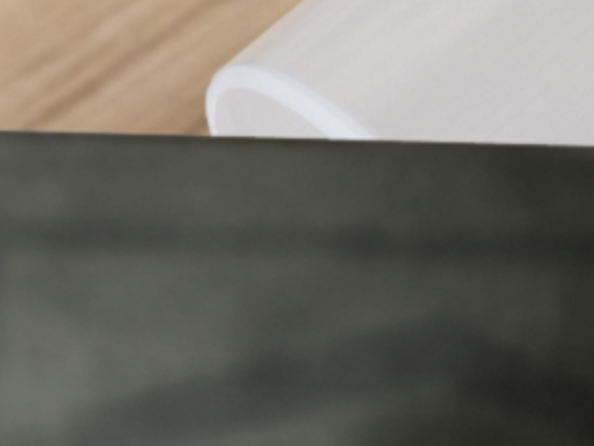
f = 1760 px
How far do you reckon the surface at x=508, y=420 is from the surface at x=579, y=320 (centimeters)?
0.6 centimeters
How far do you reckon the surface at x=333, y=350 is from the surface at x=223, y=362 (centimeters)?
0.5 centimeters
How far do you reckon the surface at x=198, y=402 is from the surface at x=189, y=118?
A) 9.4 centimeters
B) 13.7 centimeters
B
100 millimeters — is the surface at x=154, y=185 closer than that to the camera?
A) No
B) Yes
B
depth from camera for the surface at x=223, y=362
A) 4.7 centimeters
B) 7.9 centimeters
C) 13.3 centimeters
B
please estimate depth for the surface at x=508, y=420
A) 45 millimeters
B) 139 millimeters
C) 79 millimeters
C
